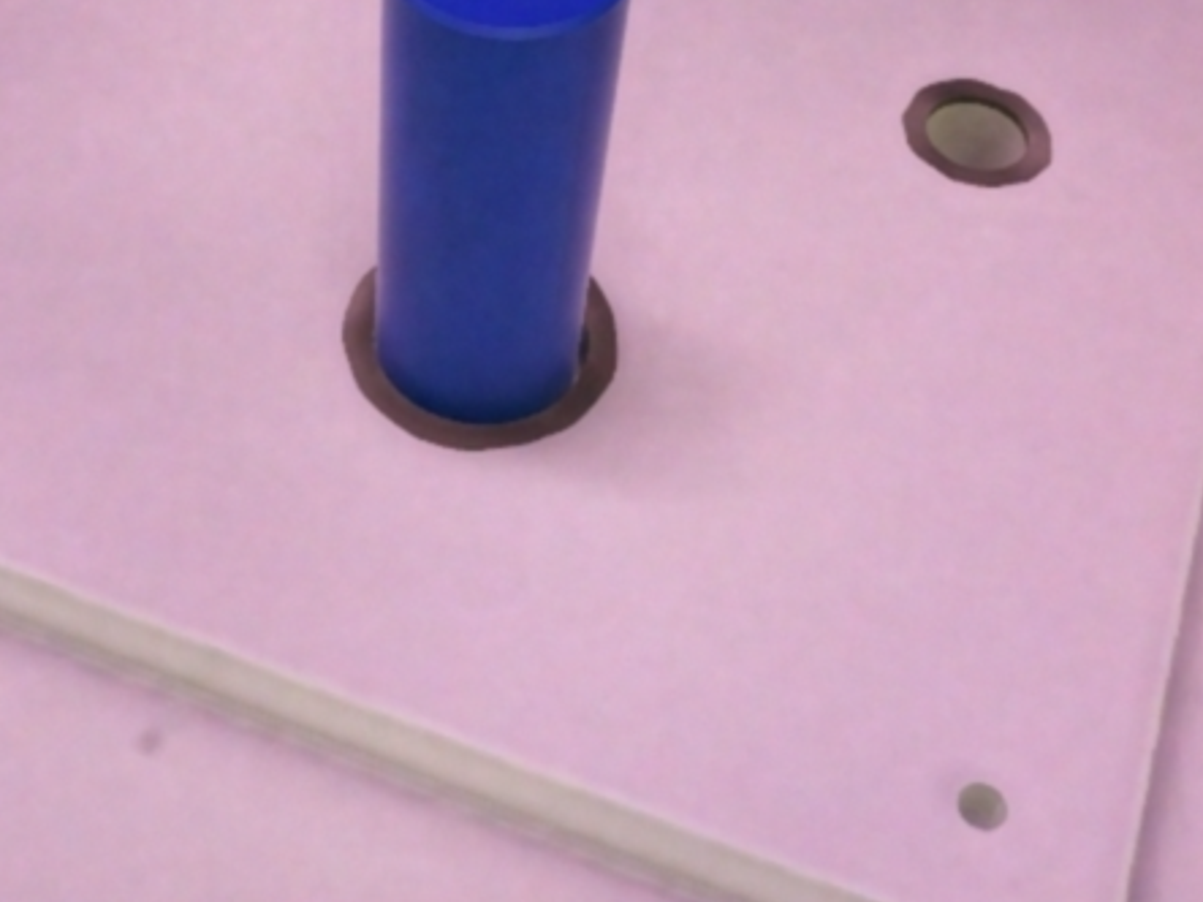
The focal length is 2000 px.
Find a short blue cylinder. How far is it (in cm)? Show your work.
Pixel: (471, 161)
Edges: (377, 143), (607, 147)
Size in pixels = sqrt((607 - 377)**2 + (147 - 143)**2) = 230 px
True size ~ 1.6 cm
Depth = focal length * true size / size in pixels = 2000 * 1.6 / 230 = 13.9 cm
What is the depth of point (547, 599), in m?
0.144
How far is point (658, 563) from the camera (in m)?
0.146
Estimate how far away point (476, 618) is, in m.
0.143
